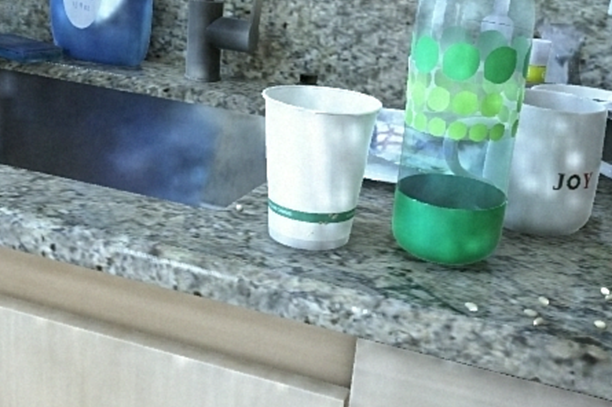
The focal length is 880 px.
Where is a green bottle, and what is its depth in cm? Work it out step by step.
Pixel: (462, 52)
Edges: (407, 97), (519, 112)
Size in pixels = sqrt((519 - 407)^2 + (112 - 97)^2) = 113 px
True size: about 7.9 cm
Distance = focal length * true size / size in pixels = 880 * 7.9 / 113 = 61.5 cm
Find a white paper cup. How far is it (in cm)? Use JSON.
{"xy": [319, 120], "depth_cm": 61.3}
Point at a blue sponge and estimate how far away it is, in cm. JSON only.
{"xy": [10, 44], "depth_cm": 120.2}
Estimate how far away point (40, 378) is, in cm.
73.9
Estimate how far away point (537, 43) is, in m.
1.036
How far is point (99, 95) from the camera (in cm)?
119.3
